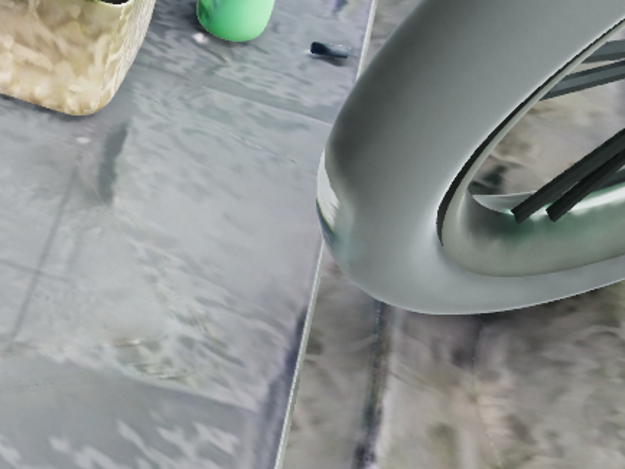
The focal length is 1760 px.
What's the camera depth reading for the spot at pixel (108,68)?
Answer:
About 120.1 cm
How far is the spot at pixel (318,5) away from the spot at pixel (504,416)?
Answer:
About 39.0 cm
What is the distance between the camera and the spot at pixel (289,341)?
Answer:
About 112.2 cm
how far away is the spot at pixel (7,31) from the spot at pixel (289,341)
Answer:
About 29.3 cm
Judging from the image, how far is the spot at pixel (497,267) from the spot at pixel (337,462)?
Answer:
About 15.8 cm
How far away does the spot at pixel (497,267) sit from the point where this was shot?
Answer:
About 112.3 cm
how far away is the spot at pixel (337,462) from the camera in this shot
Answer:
About 110.7 cm
